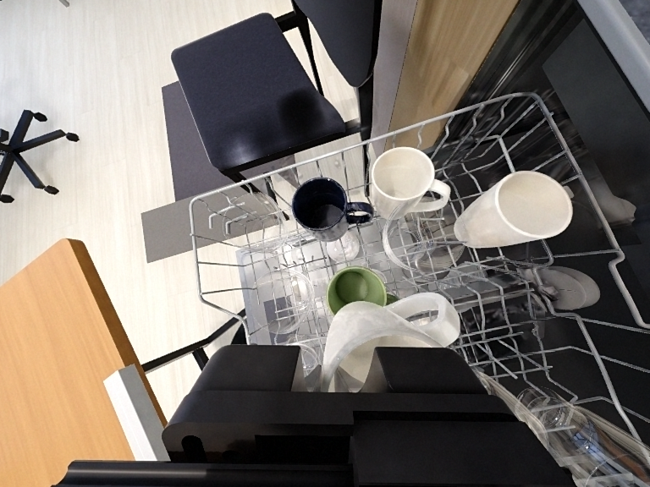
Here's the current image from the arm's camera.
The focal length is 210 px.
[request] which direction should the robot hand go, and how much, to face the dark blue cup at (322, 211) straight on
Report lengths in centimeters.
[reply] left: 0.9 and up: 5.1
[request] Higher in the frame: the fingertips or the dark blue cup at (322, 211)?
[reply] The dark blue cup at (322, 211).
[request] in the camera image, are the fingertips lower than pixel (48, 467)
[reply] No.
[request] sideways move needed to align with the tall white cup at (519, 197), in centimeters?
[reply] right: 27.1
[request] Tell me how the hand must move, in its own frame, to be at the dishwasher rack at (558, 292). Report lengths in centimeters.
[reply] right: 32.9, down: 3.5 and forward: 14.8
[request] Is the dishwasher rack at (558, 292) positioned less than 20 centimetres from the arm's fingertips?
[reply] No.
